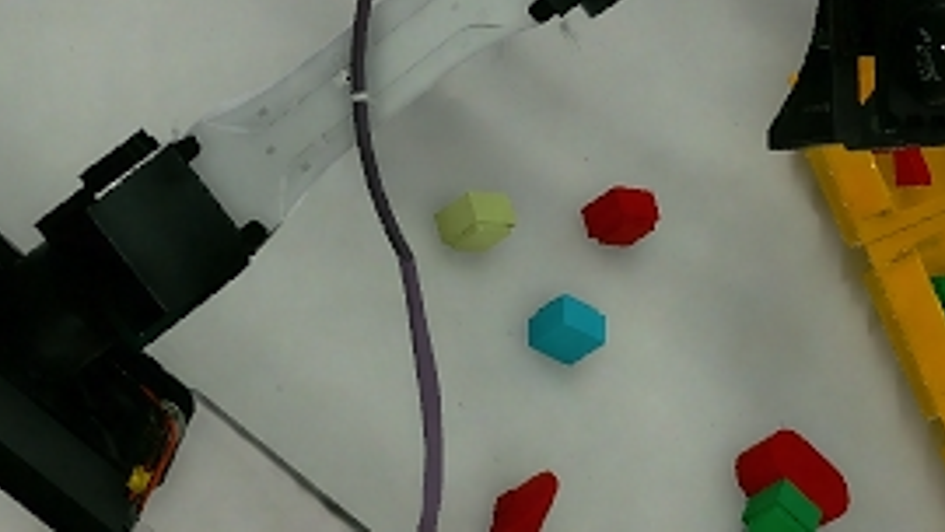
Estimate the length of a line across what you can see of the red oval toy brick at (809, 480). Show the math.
Real size ≈ 7.0 cm
Edges: (742, 451), (850, 498)
Apparent size = √((850 - 742)² + (498 - 451)²) = 118 px
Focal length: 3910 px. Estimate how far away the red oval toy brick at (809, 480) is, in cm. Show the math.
Depth = focal length × real size / apparent size = 3910 × 7.0 / 118 = 231.9 cm
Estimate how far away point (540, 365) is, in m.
2.248
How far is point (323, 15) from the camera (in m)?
2.279
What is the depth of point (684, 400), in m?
2.315
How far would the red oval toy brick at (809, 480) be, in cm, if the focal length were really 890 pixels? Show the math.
Depth = focal length × real size / apparent size = 890 × 7.0 / 118 = 52.8 cm
